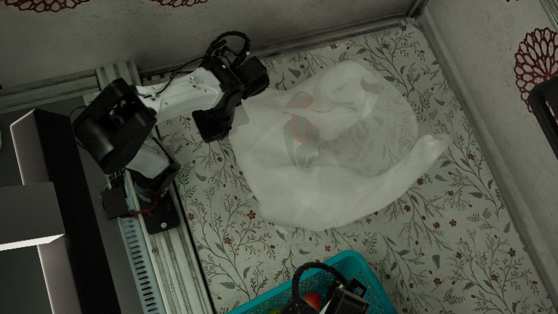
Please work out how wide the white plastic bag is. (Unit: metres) 0.36 metres.
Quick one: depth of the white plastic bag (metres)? 1.36 metres.
